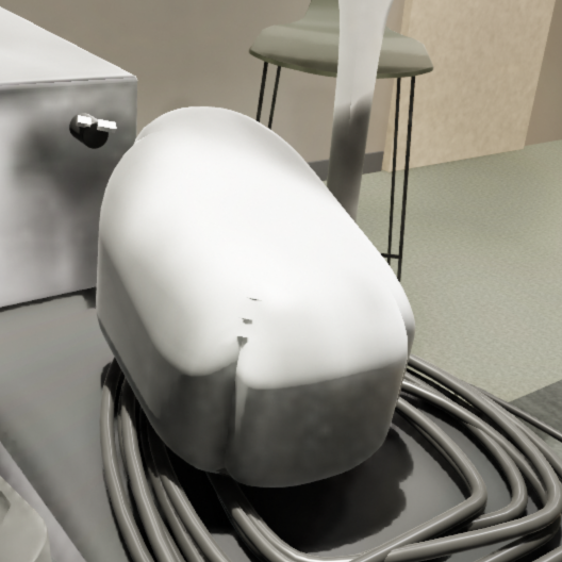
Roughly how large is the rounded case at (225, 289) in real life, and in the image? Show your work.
True size ≈ 15.5 cm
Opposite edges: (121, 159), (363, 461)
Apparent size = √((363 - 121)² + (461 - 159)²) = 387 px
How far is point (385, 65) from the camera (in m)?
1.761
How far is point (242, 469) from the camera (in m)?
0.288
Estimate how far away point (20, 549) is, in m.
0.190
